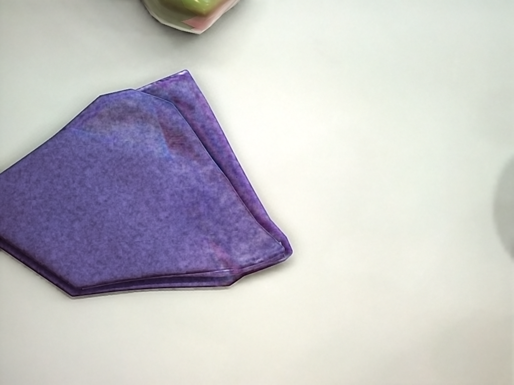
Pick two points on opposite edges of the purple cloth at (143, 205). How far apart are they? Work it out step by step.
Physical size ~ 14.0 cm
Opposite edges: (33, 270), (234, 153)
Size in pixels = sqrt((234 - 33)**2 + (270 - 153)**2) = 233 px
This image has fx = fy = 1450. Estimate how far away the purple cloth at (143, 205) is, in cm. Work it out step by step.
Depth = focal length * physical size / size in pixels = 1450 * 14.0 / 233 = 87.1 cm
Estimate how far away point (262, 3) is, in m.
0.917
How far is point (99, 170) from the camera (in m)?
0.872
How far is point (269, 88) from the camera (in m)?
0.904
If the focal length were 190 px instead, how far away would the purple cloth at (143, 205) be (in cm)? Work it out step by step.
Depth = focal length * physical size / size in pixels = 190 * 14.0 / 233 = 11.4 cm
